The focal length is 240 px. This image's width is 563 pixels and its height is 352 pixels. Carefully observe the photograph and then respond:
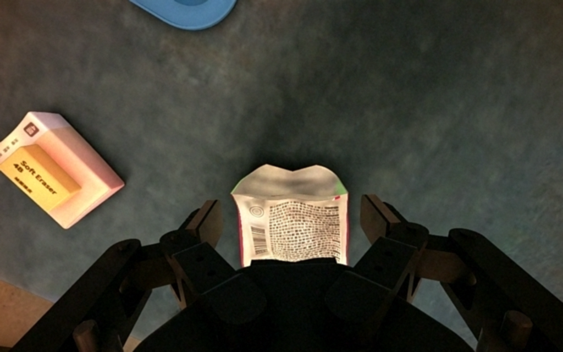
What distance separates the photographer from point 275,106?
0.621 ft

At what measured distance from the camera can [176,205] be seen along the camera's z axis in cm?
21.2

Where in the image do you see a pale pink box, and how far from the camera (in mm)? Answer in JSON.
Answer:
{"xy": [62, 134], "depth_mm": 177}

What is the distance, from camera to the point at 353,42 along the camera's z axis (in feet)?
0.581

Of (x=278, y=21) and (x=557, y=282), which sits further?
(x=557, y=282)

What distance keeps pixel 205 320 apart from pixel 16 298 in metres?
1.705

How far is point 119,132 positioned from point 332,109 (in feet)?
0.560

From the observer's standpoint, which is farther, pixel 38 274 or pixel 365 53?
pixel 38 274

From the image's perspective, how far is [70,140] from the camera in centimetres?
18.0

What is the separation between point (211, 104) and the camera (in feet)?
0.617

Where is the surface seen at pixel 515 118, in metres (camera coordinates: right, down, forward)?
(0.189, -0.046, 0.195)

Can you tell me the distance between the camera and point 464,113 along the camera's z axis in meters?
0.193

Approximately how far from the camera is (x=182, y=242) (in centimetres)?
9.9

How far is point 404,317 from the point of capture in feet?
0.205

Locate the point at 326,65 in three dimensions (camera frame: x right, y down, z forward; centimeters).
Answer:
(3.4, -8.3, 18.1)

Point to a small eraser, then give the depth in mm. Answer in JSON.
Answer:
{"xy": [55, 186], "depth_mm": 169}

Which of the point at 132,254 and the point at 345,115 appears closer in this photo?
the point at 132,254

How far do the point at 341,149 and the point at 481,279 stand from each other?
0.444ft

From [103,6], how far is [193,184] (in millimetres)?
140
